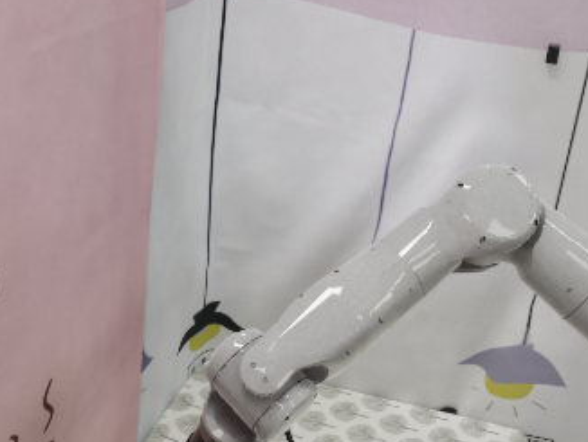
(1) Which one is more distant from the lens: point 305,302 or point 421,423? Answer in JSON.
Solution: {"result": "point 421,423"}
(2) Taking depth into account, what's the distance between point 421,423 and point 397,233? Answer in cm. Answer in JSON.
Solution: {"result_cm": 64.4}
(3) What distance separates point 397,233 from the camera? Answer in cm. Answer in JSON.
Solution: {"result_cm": 93.0}
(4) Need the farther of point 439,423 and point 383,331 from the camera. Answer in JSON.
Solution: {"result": "point 439,423"}
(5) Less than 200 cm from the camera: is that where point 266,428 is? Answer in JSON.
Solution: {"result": true}
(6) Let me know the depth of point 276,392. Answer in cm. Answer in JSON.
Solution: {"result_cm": 85.1}
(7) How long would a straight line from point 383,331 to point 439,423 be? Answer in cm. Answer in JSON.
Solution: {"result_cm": 62.7}
